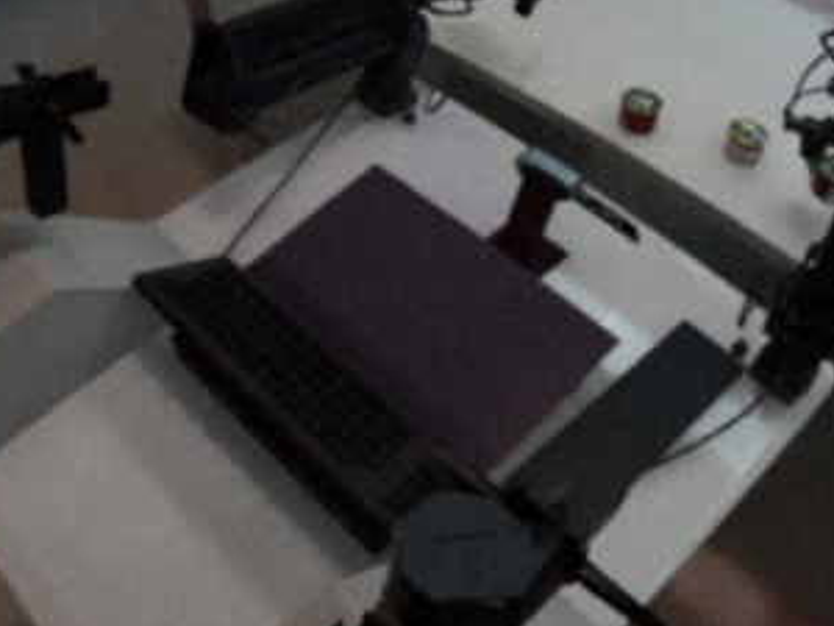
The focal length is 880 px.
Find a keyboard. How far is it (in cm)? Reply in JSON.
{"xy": [318, 410], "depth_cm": 74.5}
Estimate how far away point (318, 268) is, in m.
0.914
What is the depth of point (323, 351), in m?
0.807
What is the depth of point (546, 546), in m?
0.444
